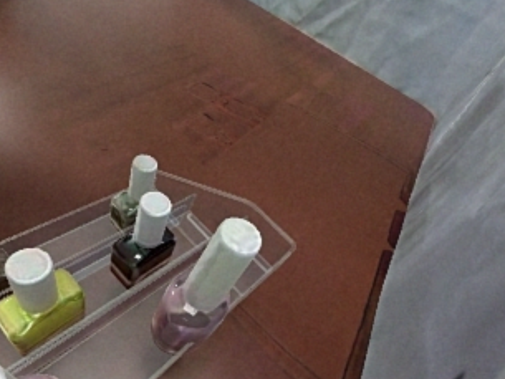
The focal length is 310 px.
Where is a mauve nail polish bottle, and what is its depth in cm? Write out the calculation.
Pixel: (196, 325)
Edges: (161, 299), (213, 332)
Span in the image = √((213 − 161)² + (332 − 299)²) = 62 px
True span ≈ 2.6 cm
Depth = focal length × true span ÷ span in the image = 310 × 2.6 ÷ 62 = 13.0 cm
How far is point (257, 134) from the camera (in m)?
0.403
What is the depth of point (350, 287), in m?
0.296
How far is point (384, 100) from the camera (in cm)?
61.9
